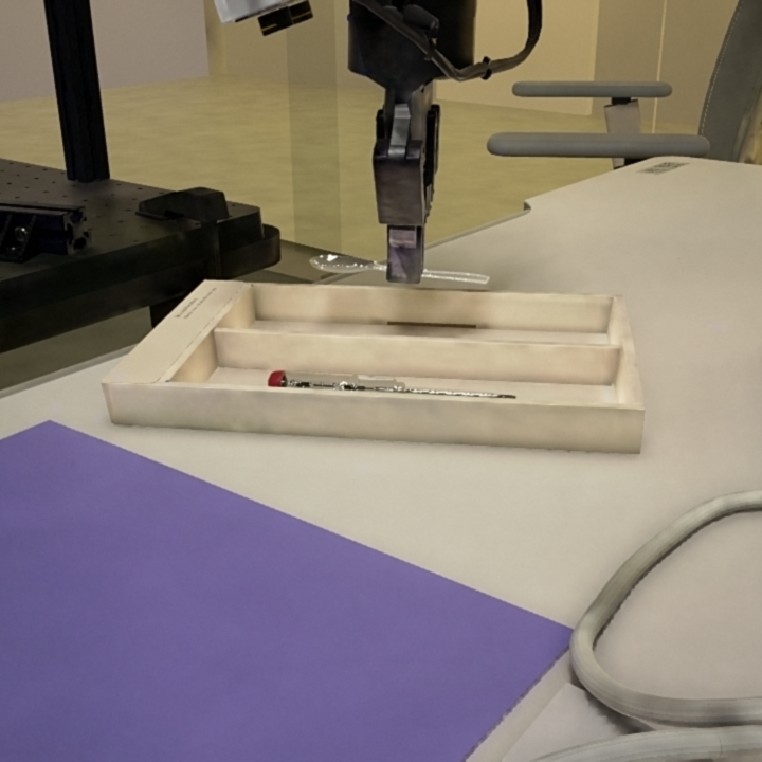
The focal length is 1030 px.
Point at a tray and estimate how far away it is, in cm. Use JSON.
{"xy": [350, 326], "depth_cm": 70.9}
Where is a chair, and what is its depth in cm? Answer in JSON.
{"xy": [736, 84], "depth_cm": 188.9}
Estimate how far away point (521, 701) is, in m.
0.358
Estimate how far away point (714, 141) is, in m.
1.959
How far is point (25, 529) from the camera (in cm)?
46.5
